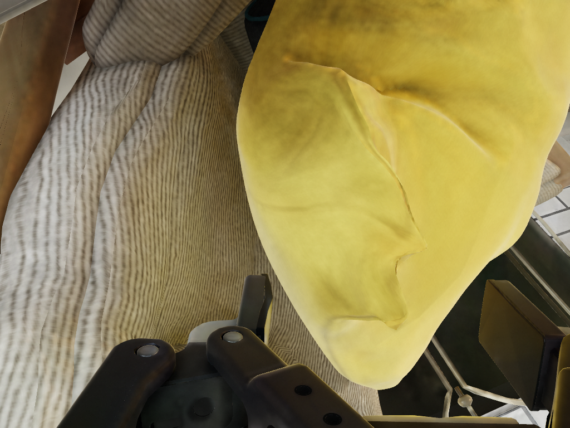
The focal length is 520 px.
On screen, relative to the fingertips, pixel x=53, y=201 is higher.
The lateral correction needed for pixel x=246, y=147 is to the left.
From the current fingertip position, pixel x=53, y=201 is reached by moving 14.3 centimeters to the left, 0.7 centimeters up and 9.1 centimeters forward.
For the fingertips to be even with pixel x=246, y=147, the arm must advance 9.5 centimeters.
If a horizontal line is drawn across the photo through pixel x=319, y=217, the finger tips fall below it.
